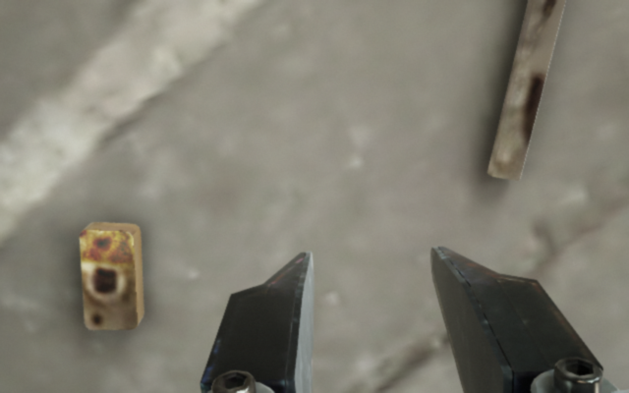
The along-axis distance from the fingertips to the long thin bar works out to 7.1 centimetres.
The small rectangular block is located 11.6 centimetres from the end effector's fingertips.
Along where the gripper points, the separation between its tips and pixel (504, 149) is 7.1 centimetres.
The z-distance from the camera to pixel (131, 324) is 22.2 centimetres.
Relative to my fingers, the long thin bar is on my right.
Pixel (132, 225) is located 11.3 centimetres from the end effector's fingertips.
Lining my fingers up with pixel (131, 324) takes a sideways move of 8.2 centimetres to the left.
To be in line with pixel (504, 149), the fingertips should slide 4.8 centimetres to the right.
